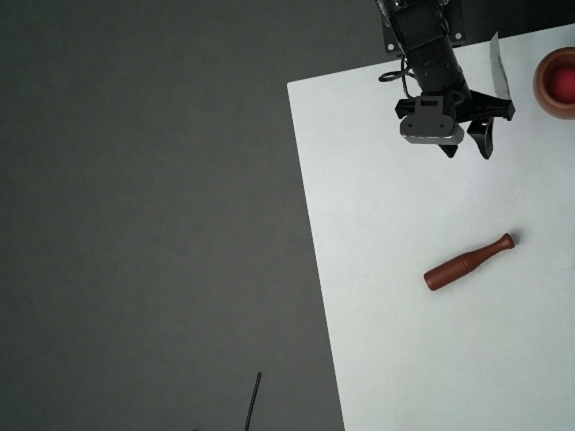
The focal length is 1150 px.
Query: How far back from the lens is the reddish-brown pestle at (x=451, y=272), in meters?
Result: Roughly 1.72 m.
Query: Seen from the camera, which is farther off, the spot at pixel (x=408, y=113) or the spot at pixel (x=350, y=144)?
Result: The spot at pixel (x=350, y=144).
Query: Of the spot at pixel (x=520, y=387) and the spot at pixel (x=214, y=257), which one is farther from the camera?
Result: The spot at pixel (x=214, y=257).
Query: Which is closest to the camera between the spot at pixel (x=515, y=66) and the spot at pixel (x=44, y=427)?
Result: The spot at pixel (x=515, y=66).
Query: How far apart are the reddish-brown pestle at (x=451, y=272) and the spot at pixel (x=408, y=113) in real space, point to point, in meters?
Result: Roughly 0.29 m.
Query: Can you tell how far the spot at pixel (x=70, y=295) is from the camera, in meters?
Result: Roughly 2.70 m.
